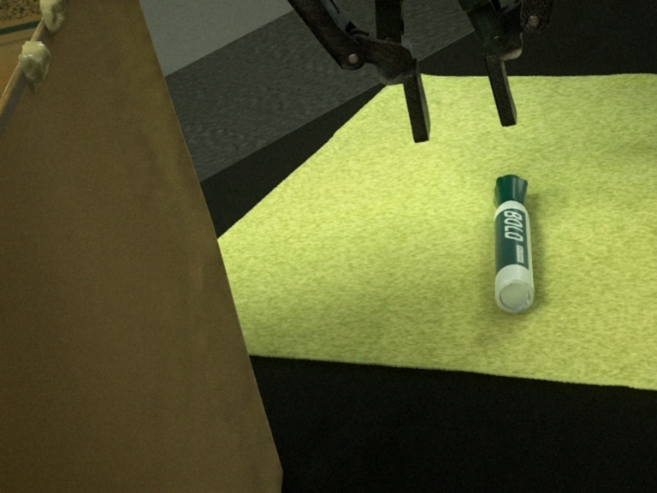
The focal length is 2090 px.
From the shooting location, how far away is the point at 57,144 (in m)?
0.642

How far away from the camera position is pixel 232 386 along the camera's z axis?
82.2cm

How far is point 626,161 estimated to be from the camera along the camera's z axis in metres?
1.097

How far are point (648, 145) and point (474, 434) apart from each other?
277 mm

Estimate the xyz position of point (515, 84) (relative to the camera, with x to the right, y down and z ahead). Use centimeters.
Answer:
(11.0, -9.5, 123.3)

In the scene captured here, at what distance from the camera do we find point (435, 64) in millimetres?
1303

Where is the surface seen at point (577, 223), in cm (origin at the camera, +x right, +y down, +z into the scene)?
(12.4, -1.1, 104.4)

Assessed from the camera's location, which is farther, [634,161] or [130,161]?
[634,161]

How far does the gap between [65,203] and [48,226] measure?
2.6 centimetres

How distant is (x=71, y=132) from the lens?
2.171 ft

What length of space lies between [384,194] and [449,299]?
0.144 meters

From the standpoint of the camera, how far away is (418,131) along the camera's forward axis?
983 mm

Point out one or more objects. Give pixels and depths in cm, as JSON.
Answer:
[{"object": "green marker", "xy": [506, 232], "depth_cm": 101.1}]

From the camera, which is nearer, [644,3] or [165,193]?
[165,193]

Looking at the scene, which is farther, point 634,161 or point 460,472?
point 634,161

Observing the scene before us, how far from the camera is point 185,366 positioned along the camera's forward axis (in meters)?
0.744

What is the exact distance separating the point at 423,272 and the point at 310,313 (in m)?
0.060

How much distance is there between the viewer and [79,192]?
2.152ft
